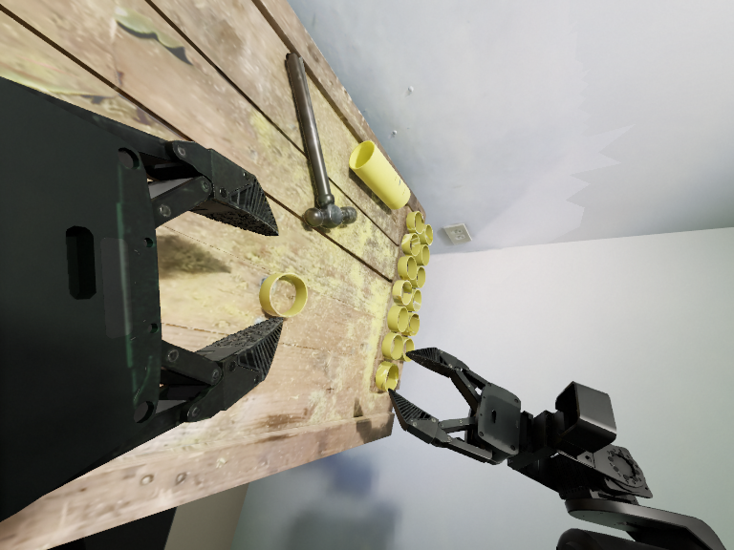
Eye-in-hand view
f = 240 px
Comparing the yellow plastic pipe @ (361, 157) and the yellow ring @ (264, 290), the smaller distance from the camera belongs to the yellow ring.
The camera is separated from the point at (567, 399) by 26.1 cm.
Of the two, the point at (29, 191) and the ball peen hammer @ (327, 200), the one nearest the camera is the point at (29, 191).
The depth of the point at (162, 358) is 8.4 cm.
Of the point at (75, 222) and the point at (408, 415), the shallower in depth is the point at (75, 222).
